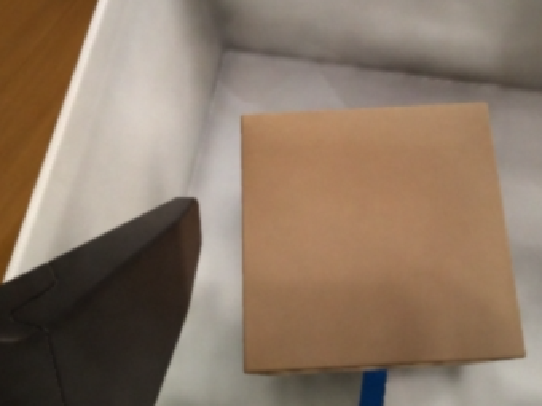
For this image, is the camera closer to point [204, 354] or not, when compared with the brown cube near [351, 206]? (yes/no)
no
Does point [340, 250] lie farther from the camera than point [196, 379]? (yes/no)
no
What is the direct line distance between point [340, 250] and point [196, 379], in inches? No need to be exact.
3
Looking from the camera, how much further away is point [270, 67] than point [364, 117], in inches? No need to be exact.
3
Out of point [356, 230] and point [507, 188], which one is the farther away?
point [507, 188]
